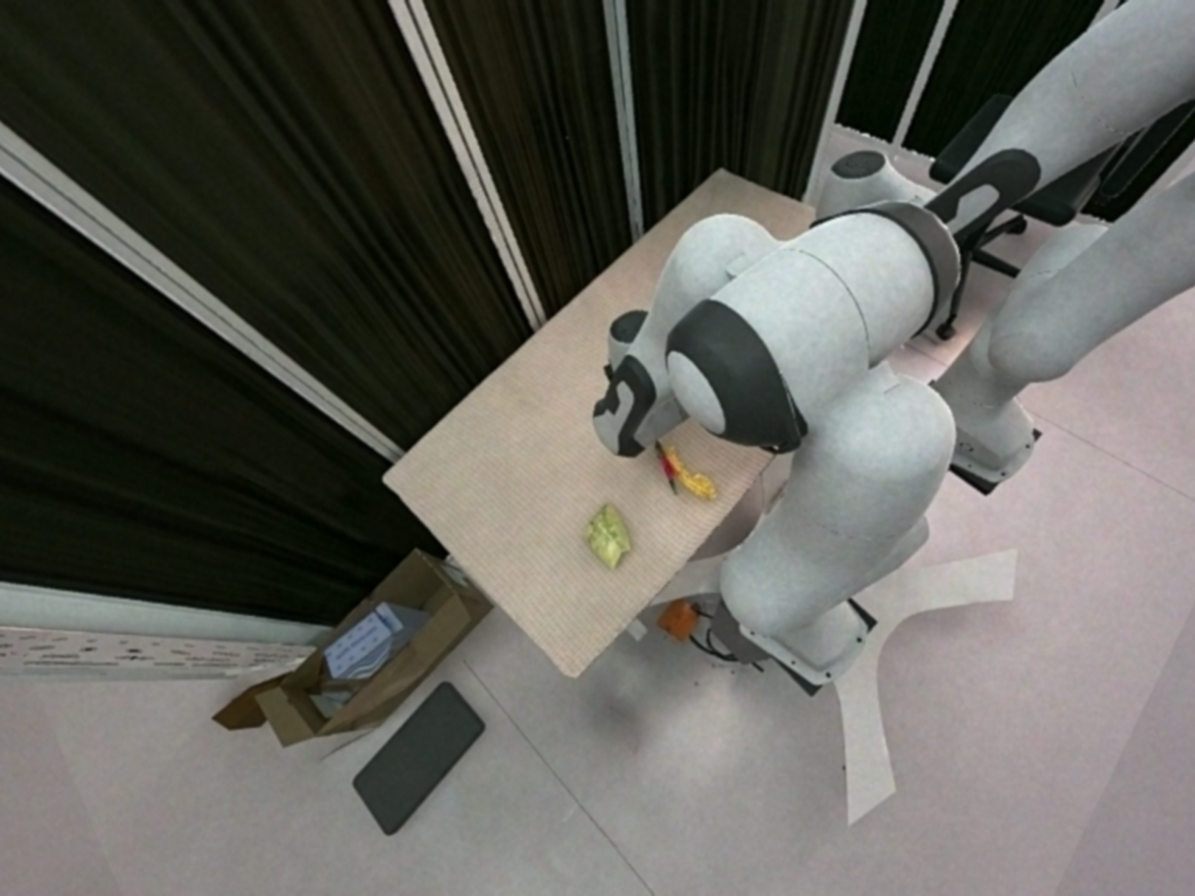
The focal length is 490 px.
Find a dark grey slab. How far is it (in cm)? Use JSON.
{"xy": [388, 792], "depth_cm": 141.8}
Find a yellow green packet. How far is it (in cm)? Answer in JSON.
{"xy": [613, 535], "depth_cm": 94.6}
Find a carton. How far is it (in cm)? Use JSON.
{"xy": [450, 621], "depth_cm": 137.8}
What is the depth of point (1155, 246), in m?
0.531
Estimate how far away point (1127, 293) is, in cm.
56.9
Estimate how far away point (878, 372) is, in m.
0.335
